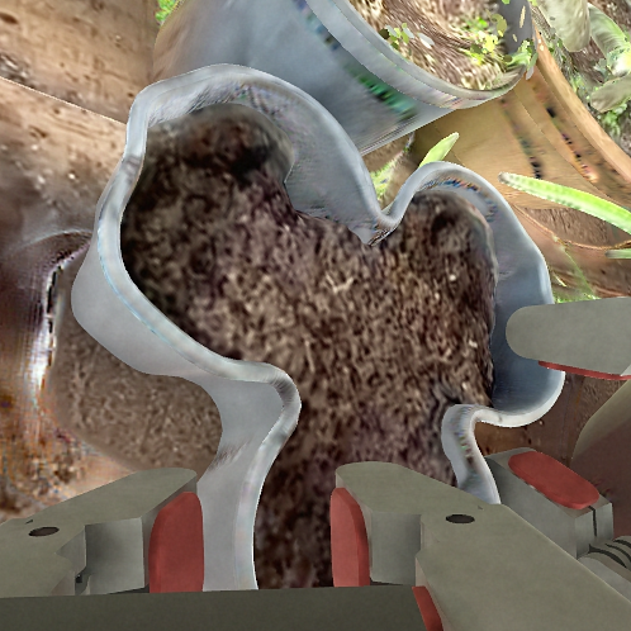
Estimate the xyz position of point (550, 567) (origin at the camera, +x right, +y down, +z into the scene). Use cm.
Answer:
(3.9, 4.2, 11.7)

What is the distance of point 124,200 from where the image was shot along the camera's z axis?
7.64 inches

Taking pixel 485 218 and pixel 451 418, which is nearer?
pixel 451 418

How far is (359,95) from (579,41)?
0.17m

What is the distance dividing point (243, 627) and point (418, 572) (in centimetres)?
8.4

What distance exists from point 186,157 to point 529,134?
0.716 feet

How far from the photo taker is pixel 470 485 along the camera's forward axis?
0.850ft

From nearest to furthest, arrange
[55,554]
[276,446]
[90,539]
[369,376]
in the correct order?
[55,554]
[90,539]
[276,446]
[369,376]

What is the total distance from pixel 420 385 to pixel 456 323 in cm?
3.9

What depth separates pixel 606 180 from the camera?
1.200 ft

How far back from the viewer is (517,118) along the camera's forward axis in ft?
1.22

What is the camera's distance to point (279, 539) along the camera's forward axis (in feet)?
0.70

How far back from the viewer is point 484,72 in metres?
0.27

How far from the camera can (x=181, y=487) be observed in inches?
7.04

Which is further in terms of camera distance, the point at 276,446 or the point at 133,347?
the point at 133,347

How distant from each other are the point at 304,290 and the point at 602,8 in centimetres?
34.1

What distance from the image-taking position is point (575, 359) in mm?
245

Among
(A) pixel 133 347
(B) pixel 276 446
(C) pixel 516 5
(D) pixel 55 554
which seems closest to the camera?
(D) pixel 55 554

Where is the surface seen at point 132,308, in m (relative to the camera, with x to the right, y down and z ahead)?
(-0.049, -0.002, 0.188)

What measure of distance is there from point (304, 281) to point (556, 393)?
0.12m

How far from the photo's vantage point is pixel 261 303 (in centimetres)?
23.2

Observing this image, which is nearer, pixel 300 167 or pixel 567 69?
pixel 300 167

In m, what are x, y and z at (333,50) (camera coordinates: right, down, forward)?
(0.006, -0.089, 0.233)
